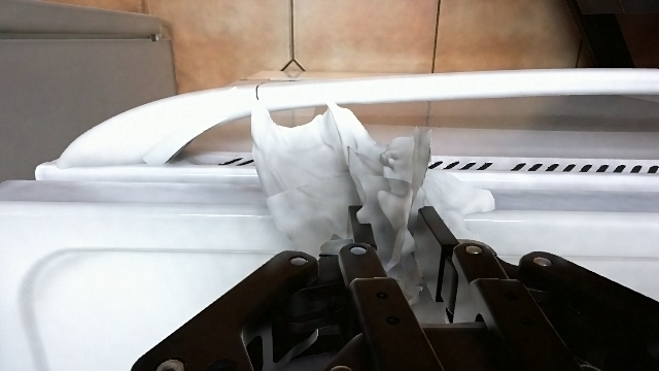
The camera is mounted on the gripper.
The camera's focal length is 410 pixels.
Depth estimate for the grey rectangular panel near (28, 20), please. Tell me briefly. About 52.8 cm.
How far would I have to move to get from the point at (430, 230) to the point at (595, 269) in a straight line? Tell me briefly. approx 10.5 cm
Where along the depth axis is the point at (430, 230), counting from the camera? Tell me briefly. About 14.5 cm.
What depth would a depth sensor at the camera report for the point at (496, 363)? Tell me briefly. The depth is 8.4 cm.
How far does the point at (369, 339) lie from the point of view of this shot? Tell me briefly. Depth: 8.1 cm.
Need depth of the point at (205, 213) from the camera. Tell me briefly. Estimated at 17.9 cm.
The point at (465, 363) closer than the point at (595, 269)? Yep.
